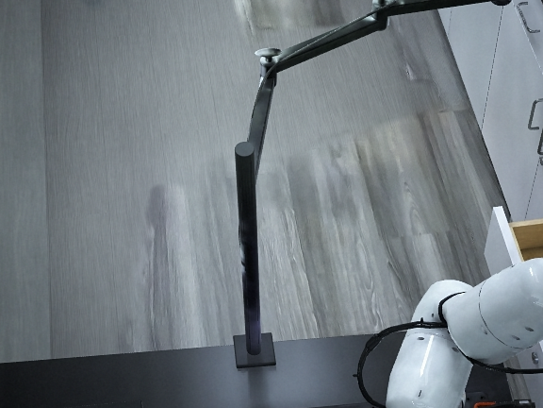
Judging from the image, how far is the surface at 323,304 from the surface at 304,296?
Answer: roughly 0.06 meters
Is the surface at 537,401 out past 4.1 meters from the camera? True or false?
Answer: False.
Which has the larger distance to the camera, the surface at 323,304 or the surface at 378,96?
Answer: The surface at 378,96 is further.
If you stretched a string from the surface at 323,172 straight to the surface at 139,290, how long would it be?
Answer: The distance is about 0.68 meters.
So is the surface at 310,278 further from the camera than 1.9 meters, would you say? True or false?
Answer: True.
